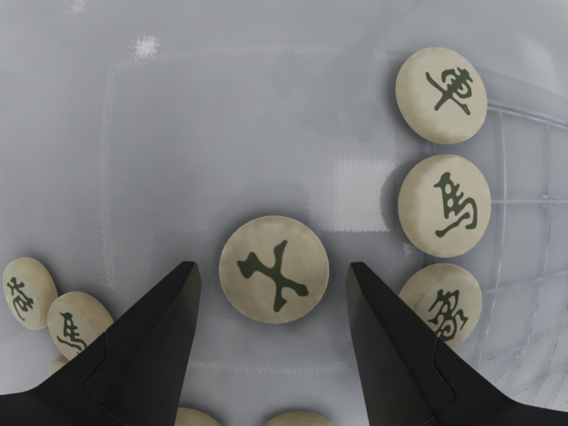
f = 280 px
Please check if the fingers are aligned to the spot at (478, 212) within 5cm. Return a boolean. False
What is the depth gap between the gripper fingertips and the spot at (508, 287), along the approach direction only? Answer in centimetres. About 0.5cm, forward only.
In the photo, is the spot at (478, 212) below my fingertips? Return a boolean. False.
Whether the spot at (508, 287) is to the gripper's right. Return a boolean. True
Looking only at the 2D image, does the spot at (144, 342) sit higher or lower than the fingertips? In the 2D image, the spot at (144, 342) appears lower than the fingertips.
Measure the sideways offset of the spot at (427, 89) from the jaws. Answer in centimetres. I'd say 5.1cm right.
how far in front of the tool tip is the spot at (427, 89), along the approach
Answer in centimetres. 2.7cm along the approach axis.
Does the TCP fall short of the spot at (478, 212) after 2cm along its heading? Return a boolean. False
